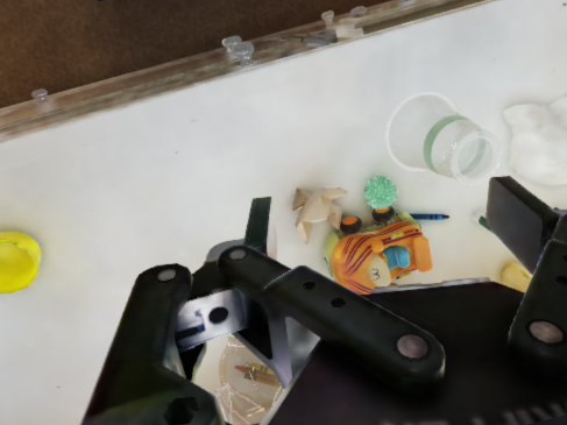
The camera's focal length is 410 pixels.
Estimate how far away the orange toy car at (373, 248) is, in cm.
48.8
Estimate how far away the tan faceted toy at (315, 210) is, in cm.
45.2
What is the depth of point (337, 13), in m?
1.248
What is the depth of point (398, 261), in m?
0.483
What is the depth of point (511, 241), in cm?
14.8
